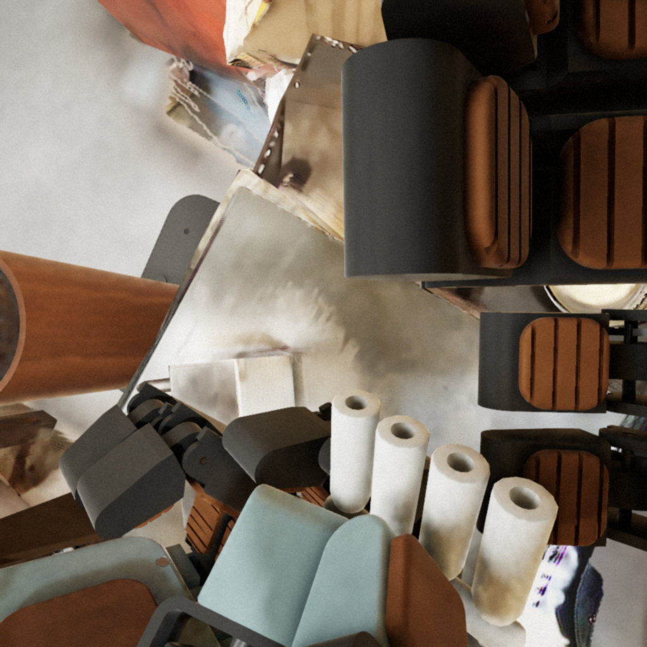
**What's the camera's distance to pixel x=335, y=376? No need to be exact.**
It's 36 cm away.

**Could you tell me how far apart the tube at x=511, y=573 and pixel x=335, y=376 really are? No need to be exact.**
About 29 cm, straight-line.

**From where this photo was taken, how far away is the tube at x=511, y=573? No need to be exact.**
Somewhere near 8 cm.

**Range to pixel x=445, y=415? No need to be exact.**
I'd say 34 cm.

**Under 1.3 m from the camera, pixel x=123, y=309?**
yes

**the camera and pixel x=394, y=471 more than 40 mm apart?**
yes

